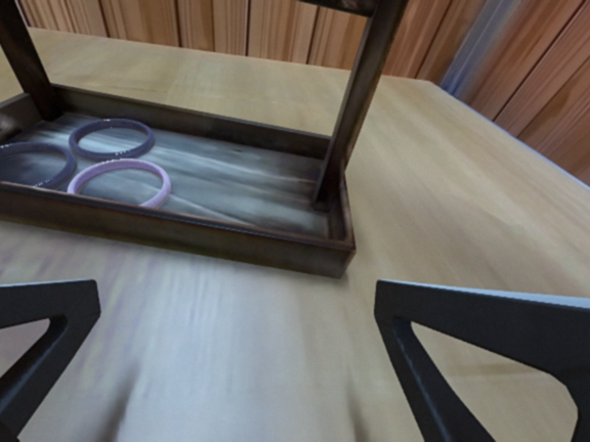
Any idea how far pixel x=183, y=312 is from the dark slate-blue bangle located at x=96, y=159? Answer in a sentence. It comes to 15.6 centimetres.
How far does the camera sit from pixel x=578, y=135? Tell me briefly. About 44.3 centimetres.
Between the lavender bangle bracelet located at x=124, y=164 and pixel x=166, y=34, what's closest to the camera? Answer in a sentence. The lavender bangle bracelet located at x=124, y=164 is nearer.
Hey, which is nearer the camera, the dark slate-blue bangle located at x=96, y=159 or pixel x=122, y=242? Answer in a sentence. Pixel x=122, y=242 is closer to the camera.
Estimate how far from the lens pixel x=346, y=2 is. Answer in a sentence. I'd estimate 13.5 centimetres.
